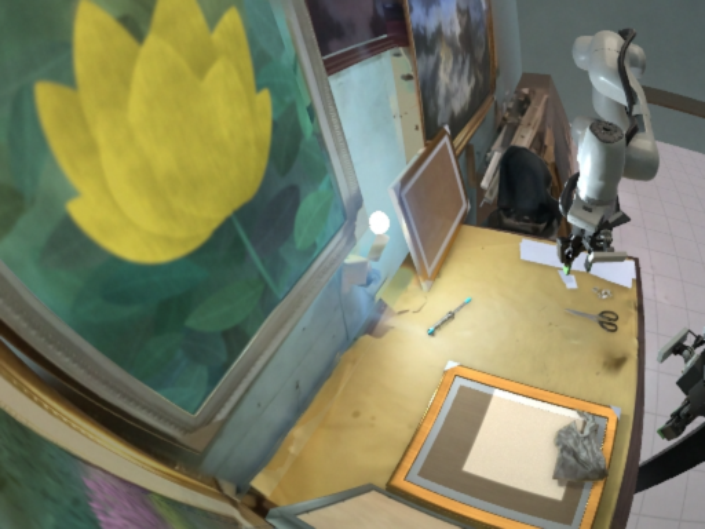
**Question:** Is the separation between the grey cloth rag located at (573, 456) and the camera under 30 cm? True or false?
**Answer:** false

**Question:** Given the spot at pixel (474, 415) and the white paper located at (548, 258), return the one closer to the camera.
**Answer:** spot at pixel (474, 415)

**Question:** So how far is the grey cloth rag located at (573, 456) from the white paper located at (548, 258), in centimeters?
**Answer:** 64.7

